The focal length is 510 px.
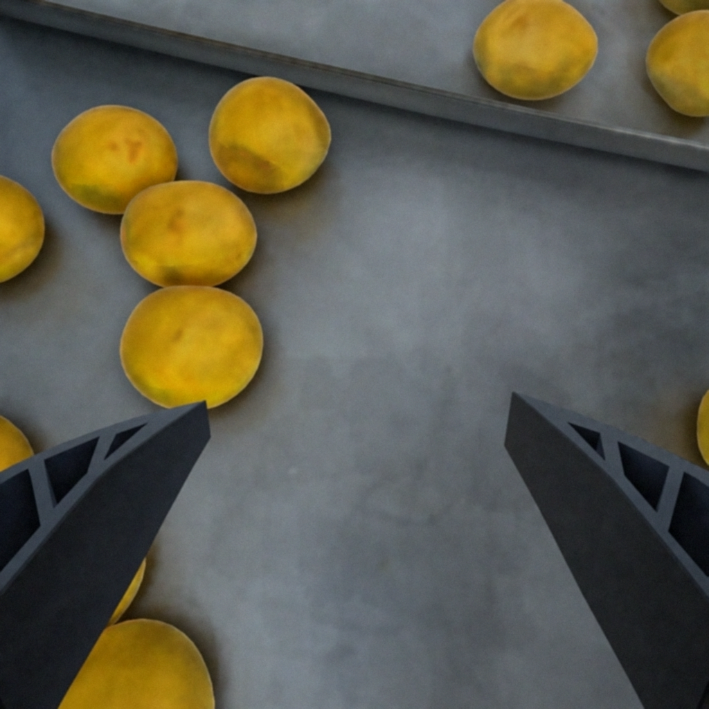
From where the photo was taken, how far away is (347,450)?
0.834ft

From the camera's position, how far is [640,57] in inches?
13.93

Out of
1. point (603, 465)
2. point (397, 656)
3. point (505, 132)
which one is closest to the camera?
point (603, 465)

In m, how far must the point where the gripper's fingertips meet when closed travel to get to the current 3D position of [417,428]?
0.138

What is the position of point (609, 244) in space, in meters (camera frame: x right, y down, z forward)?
(0.151, -0.065, 0.301)

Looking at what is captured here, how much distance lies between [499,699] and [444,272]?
0.209 m

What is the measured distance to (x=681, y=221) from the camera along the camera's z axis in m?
0.307

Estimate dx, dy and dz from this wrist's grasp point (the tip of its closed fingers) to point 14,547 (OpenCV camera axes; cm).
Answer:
(-5.9, 1.7, -3.8)

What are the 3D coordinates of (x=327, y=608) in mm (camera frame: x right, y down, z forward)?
(-12, 114, 228)

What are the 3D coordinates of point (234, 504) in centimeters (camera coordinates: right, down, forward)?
(-5.8, 7.2, 24.4)

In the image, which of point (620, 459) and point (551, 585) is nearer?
point (620, 459)

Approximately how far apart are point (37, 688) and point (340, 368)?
0.206m

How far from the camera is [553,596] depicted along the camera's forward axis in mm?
231

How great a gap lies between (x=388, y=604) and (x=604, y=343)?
0.577 feet

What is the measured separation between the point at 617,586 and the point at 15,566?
0.090 meters

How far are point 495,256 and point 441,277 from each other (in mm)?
35

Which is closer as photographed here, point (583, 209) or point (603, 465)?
point (603, 465)

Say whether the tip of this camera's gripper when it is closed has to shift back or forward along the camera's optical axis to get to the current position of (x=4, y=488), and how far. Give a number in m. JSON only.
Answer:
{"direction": "back", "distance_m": 0.042}

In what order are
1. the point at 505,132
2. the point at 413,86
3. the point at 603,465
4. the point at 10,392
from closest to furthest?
the point at 603,465, the point at 10,392, the point at 413,86, the point at 505,132

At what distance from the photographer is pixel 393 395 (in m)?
0.265

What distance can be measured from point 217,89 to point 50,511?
0.336 meters

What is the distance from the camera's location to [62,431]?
0.841 ft

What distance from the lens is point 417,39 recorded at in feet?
1.174

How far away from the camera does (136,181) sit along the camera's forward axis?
0.922 feet

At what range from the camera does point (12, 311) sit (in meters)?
0.280

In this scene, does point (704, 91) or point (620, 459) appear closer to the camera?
point (620, 459)

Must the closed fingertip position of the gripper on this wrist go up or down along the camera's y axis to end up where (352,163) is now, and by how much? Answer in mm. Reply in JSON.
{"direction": "up", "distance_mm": 137}
